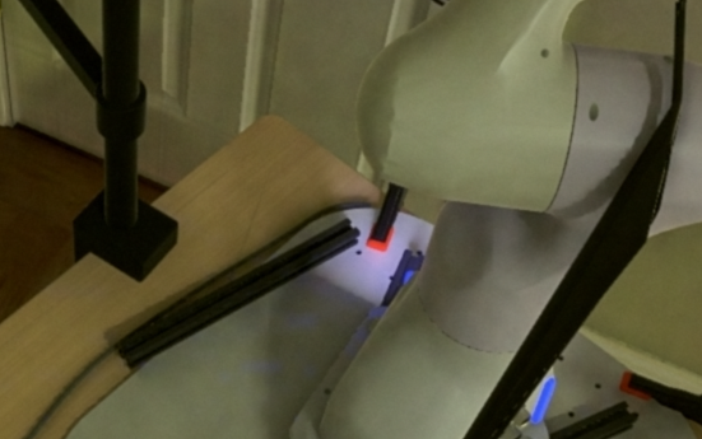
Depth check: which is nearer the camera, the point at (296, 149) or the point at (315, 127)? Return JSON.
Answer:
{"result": "point at (296, 149)"}
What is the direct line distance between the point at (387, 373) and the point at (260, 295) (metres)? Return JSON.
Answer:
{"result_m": 0.20}
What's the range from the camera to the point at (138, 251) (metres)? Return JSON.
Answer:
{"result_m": 1.25}
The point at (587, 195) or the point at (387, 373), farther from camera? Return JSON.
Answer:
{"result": "point at (387, 373)"}
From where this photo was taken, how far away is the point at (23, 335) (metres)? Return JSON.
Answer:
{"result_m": 1.22}
